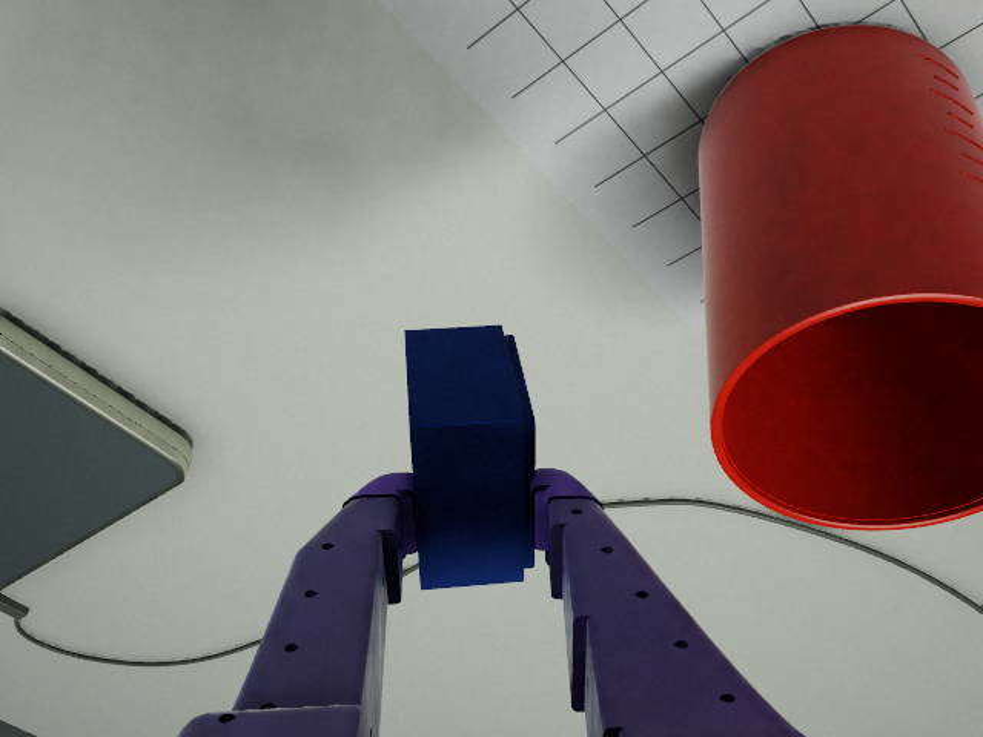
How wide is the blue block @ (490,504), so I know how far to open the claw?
1.9 cm

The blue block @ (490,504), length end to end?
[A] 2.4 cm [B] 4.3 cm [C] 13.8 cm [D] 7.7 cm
[B]

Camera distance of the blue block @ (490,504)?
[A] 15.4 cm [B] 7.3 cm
[A]

